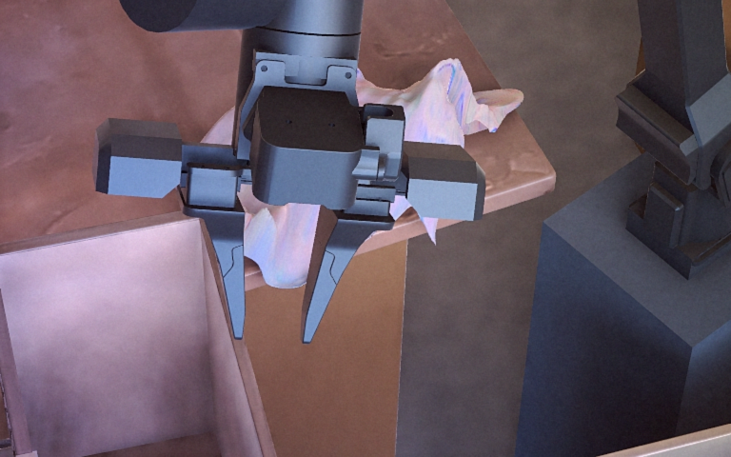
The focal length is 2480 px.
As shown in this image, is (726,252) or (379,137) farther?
(726,252)

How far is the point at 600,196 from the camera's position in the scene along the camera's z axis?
168.9 centimetres

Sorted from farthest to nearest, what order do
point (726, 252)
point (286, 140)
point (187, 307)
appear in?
point (726, 252) > point (187, 307) > point (286, 140)

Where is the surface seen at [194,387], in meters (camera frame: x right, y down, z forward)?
(-0.097, 0.090, 1.405)

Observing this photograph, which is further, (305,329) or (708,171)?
(708,171)

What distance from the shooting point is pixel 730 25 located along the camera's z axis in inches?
77.64

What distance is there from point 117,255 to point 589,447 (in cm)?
57.9

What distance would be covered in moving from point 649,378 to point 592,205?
12.3 centimetres

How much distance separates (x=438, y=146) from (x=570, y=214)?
460 millimetres

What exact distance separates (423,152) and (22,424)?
236 millimetres

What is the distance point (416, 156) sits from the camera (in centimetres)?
119.4

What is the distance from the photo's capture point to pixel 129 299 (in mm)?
1333

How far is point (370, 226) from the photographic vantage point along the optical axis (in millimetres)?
1190

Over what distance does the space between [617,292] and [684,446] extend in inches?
5.80

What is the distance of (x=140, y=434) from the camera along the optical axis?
142.7 cm

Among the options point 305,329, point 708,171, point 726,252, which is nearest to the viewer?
point 305,329

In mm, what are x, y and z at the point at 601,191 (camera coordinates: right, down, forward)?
(160, -25, 1692)

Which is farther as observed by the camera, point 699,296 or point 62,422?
point 699,296

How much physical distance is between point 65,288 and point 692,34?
404mm

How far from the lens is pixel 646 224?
163.9 cm

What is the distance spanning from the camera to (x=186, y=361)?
1.386m

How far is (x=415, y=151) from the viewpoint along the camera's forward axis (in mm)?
1207

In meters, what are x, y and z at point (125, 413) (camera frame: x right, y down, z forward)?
(-0.136, 0.105, 1.408)
